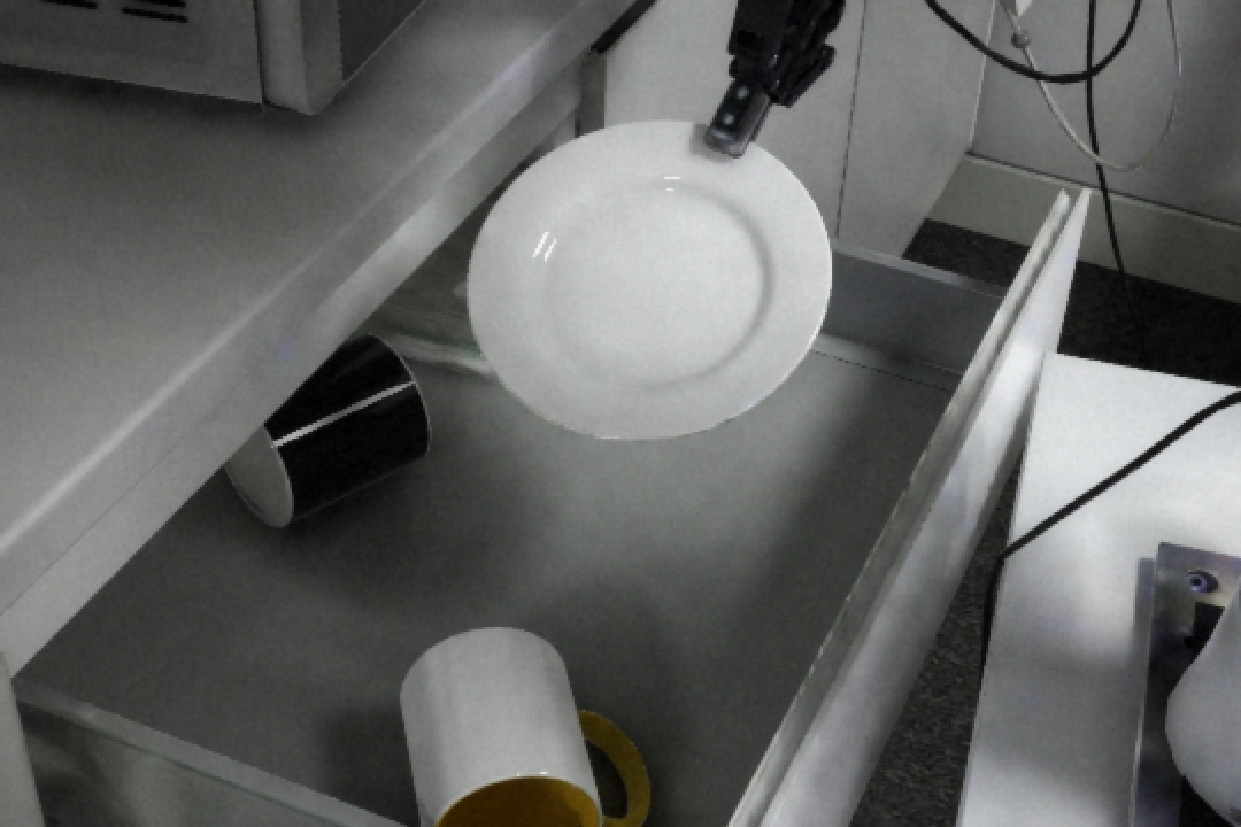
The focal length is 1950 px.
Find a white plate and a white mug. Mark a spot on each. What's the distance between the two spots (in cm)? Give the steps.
White plate: at (605, 304), depth ≈ 101.2 cm
White mug: at (532, 766), depth ≈ 87.3 cm
Offset in the image plane ≈ 21.5 cm
Depth offset = 101.2 − 87.3 = 13.9 cm
Straight-line distance = √(offset in the image plane² + depth offset²) = √(21.5² + 13.9²) = 25.6 cm
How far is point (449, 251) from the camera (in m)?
1.239
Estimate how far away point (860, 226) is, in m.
2.120
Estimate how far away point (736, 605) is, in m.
1.079
